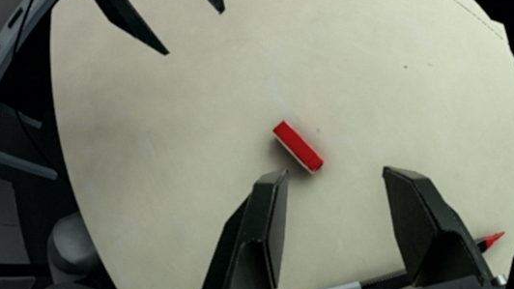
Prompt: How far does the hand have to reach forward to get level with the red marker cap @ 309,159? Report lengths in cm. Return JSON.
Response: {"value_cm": 2.9}

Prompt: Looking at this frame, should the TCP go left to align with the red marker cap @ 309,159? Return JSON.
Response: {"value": true}

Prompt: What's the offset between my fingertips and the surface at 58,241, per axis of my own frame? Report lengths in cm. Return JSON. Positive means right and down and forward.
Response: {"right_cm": -35.3, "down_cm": 15.9, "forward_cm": 2.2}

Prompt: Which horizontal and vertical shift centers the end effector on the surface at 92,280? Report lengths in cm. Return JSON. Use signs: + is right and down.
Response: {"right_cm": -31.7, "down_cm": 22.6}

